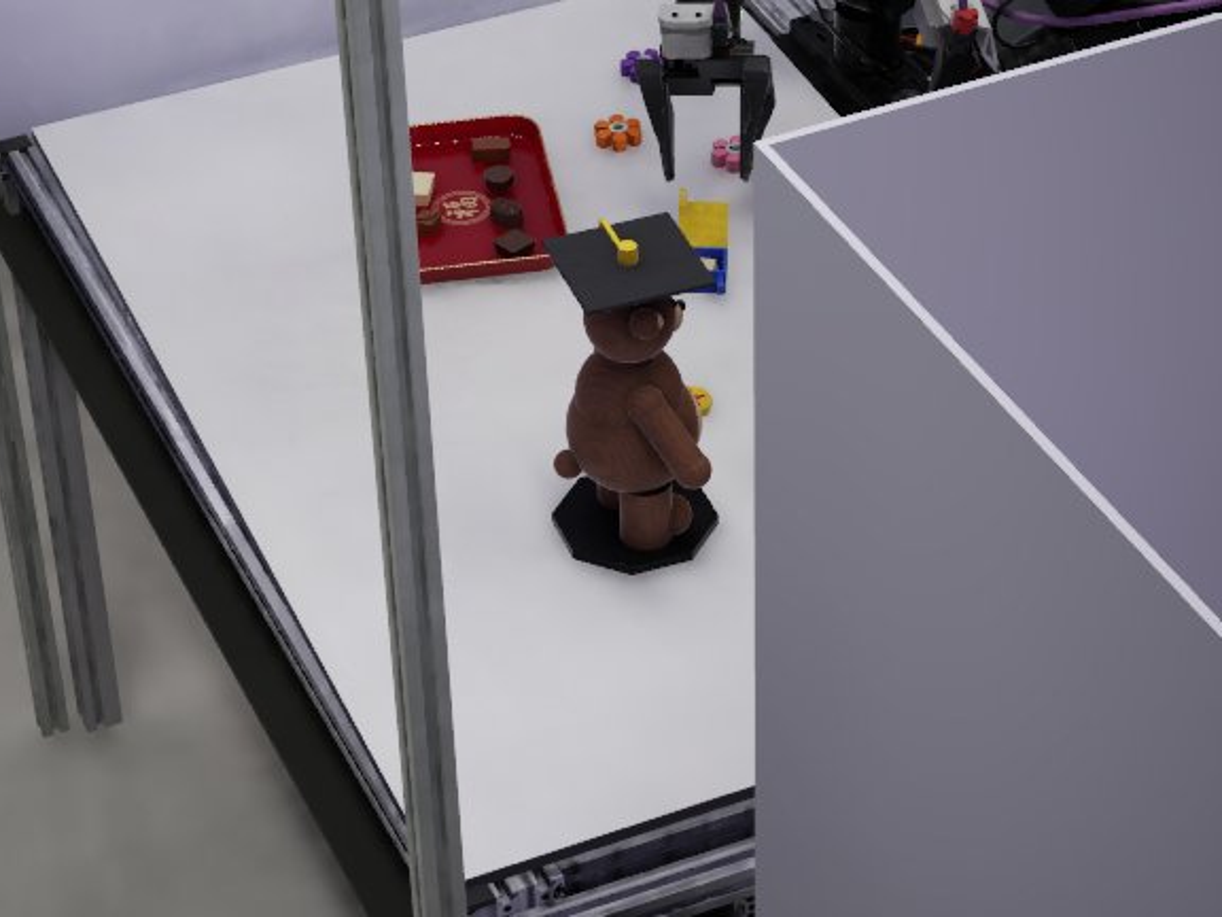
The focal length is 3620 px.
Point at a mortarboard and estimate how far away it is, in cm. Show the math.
Location: (660, 262)
Edges: (560, 275), (691, 245)
Size in pixels = sqrt((691 - 560)^2 + (275 - 245)^2) = 134 px
Physical size ≈ 10.6 cm
Distance = focal length * physical size / size in pixels = 3620 * 10.6 / 134 = 286.4 cm
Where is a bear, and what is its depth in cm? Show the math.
Location: (614, 525)
Edges: (560, 451), (702, 427)
Size in pixels = sqrt((702 - 560)^2 + (451 - 427)^2) = 144 px
Physical size ≈ 11.3 cm
Distance = focal length * physical size / size in pixels = 3620 * 11.3 / 144 = 284.1 cm
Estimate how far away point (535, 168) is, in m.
3.338
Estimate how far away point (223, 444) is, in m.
3.036
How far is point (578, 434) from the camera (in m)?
2.831
